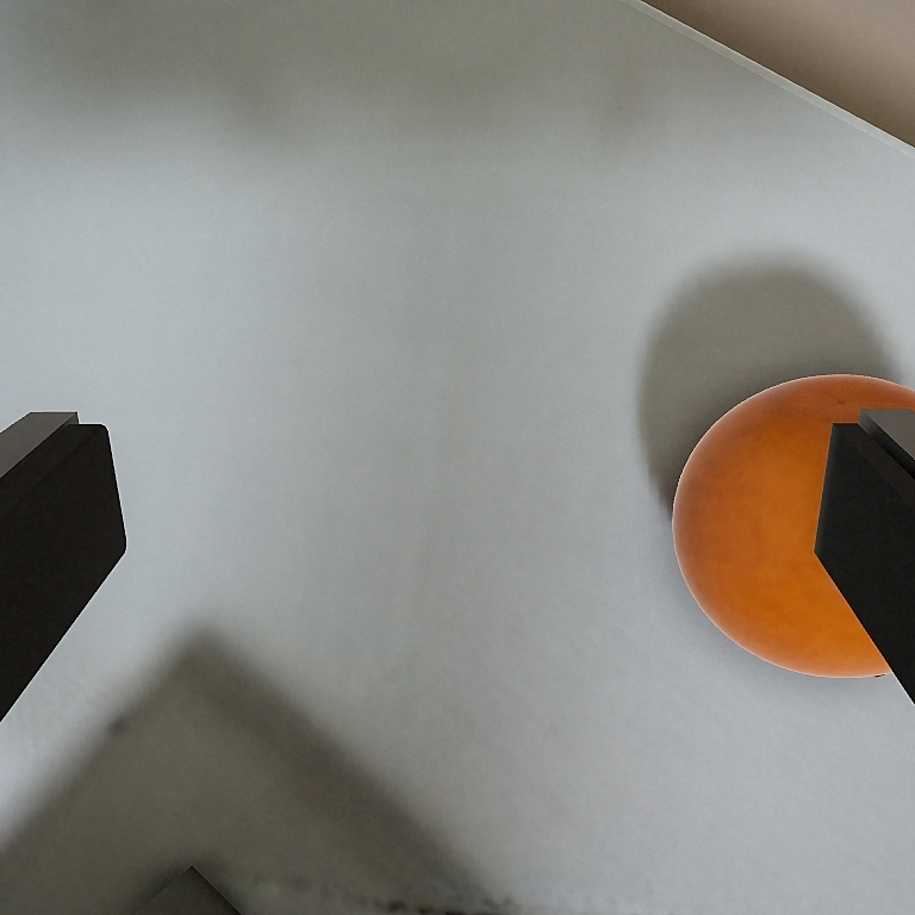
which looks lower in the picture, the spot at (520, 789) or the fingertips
the spot at (520, 789)

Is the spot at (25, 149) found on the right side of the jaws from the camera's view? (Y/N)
N

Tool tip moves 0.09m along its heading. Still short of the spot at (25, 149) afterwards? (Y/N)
Y

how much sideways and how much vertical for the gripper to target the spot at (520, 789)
0.008m to the right and 0.079m down

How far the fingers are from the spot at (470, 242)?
0.102m

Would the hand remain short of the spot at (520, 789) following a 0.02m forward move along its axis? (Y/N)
Y

